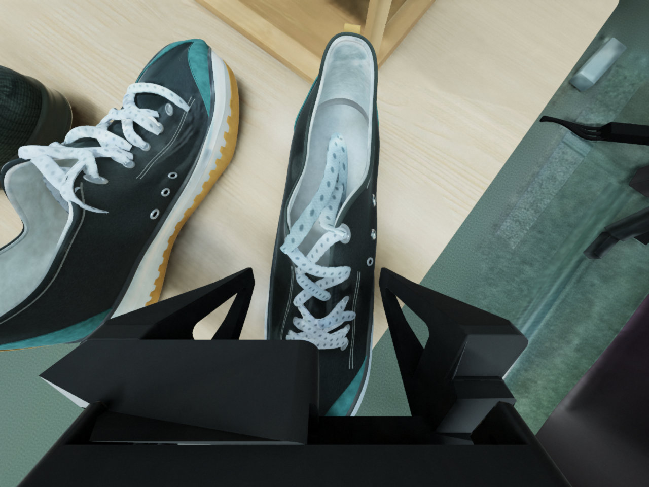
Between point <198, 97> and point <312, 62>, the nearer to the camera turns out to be point <198, 97>.
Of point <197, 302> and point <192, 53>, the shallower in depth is point <197, 302>.
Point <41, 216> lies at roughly 12 cm from the camera.
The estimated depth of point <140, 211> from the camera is 13 cm.
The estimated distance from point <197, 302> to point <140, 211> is 10 cm.
